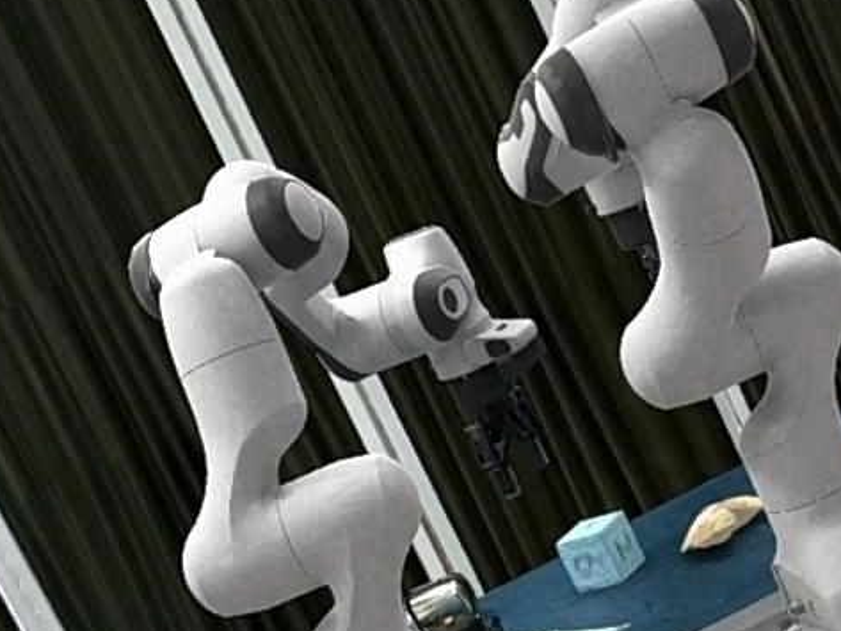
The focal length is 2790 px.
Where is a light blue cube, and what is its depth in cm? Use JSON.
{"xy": [610, 553], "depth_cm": 345.8}
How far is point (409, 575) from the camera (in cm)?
388.1
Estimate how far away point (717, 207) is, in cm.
266.5
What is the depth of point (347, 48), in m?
3.795
